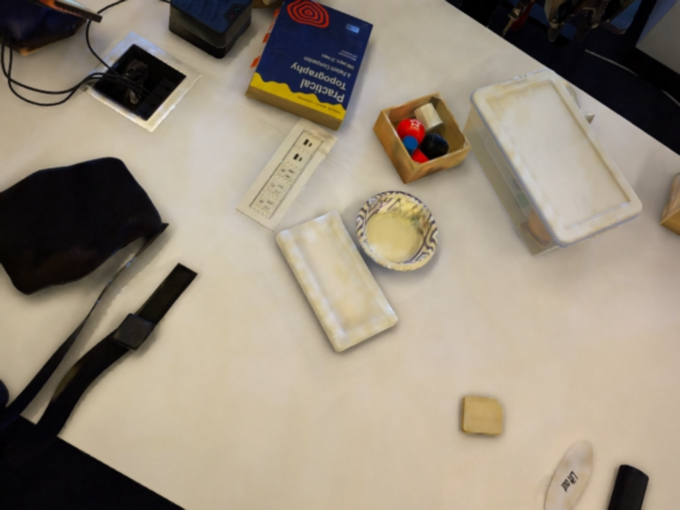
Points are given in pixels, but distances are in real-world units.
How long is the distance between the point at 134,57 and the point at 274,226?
0.45 m

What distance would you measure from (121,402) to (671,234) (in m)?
1.10

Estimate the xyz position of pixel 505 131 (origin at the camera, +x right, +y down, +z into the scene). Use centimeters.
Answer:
(30.2, -22.6, 125.7)

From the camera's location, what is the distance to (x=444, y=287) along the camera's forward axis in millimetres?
1234

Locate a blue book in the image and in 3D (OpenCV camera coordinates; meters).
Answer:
(309,32), at (-0.059, -0.430, 1.328)

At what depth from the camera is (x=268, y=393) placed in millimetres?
1090

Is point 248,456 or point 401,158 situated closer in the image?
point 248,456

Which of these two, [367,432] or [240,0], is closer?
[367,432]

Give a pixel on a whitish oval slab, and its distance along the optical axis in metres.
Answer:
[582, 460], 1.163 metres

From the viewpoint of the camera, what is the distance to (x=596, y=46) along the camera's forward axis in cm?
263.3

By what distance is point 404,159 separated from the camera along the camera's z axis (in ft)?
4.15

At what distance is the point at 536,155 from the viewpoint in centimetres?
125.2

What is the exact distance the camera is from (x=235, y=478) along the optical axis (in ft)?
3.38

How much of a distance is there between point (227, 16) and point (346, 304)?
0.58 meters

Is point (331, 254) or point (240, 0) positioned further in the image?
point (240, 0)

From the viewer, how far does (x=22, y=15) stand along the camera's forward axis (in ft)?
3.83

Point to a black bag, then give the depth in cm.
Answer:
(96, 202), 109.5 cm

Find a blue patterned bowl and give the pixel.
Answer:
(392, 232)

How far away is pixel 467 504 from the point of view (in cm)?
109.3

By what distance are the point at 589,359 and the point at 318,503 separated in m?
0.56

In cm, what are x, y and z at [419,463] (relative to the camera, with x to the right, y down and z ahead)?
(12.7, 33.3, 110.1)

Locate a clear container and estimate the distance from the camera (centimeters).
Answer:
(529, 223), 125.8 centimeters

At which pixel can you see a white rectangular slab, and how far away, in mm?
[315, 264], 1173 mm
